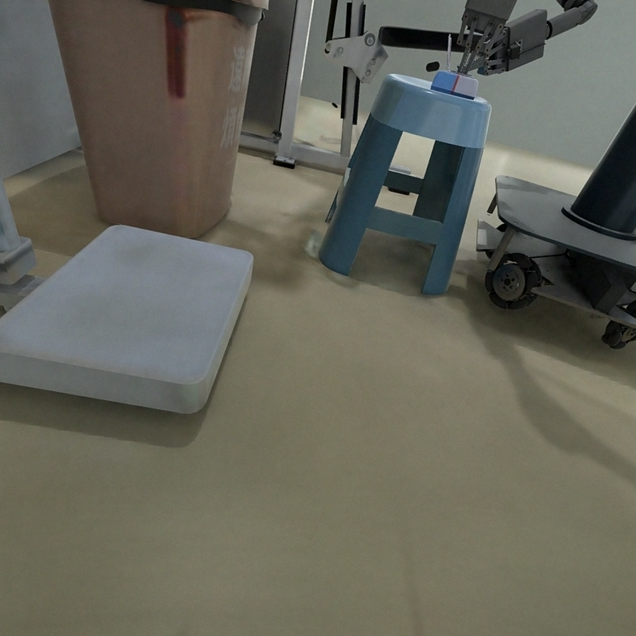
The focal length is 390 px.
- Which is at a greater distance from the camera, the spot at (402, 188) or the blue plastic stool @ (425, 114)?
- The spot at (402, 188), it's more distant.
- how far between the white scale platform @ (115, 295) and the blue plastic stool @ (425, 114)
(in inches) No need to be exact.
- ~28 in
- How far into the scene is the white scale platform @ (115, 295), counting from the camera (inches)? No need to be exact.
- Somewhere near 25 in.
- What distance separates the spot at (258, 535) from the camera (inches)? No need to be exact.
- That's 19 in.
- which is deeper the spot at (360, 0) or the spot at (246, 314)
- The spot at (360, 0), by depth.
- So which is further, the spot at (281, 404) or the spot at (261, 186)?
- The spot at (261, 186) lies farther out.
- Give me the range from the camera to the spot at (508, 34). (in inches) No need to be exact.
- It's roughly 35 in from the lens.
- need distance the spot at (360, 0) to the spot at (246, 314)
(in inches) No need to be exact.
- It's about 51 in.
